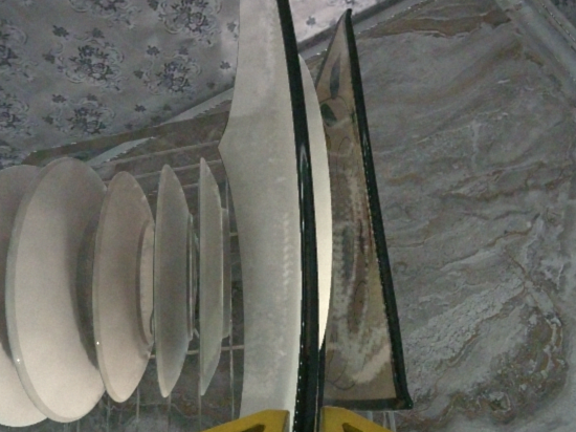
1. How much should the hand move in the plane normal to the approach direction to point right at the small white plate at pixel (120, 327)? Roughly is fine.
Left 13 cm / down 10 cm
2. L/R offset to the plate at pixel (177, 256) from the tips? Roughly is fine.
Left 9 cm
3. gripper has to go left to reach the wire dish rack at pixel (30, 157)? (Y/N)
Y
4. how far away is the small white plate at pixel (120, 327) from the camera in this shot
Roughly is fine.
Around 29 cm
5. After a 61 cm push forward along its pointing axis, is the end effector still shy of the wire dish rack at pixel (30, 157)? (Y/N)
N
